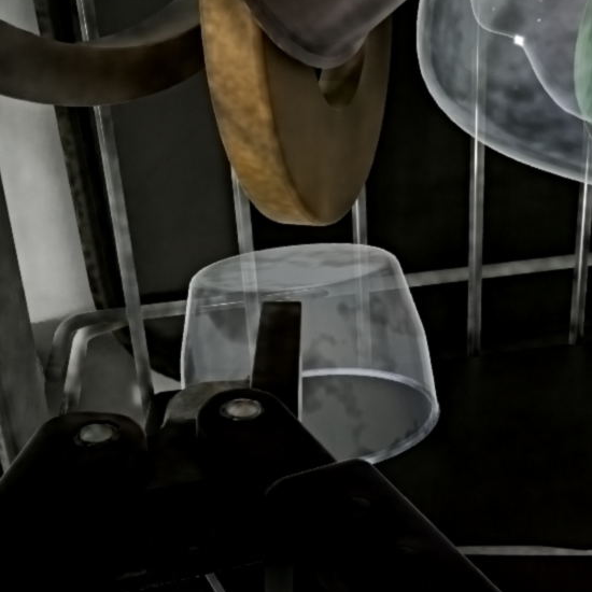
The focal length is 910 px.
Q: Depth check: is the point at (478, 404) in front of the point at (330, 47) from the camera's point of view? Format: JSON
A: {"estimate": false}
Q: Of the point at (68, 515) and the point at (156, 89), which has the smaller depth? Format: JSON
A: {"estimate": "point at (68, 515)"}
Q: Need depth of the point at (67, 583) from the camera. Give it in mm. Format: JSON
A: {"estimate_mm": 97}
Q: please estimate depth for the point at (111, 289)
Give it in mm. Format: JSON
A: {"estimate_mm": 288}
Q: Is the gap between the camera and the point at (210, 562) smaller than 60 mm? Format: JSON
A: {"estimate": false}
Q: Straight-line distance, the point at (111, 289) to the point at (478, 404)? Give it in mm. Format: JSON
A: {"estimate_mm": 122}
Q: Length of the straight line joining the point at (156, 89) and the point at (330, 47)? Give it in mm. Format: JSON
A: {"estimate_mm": 32}
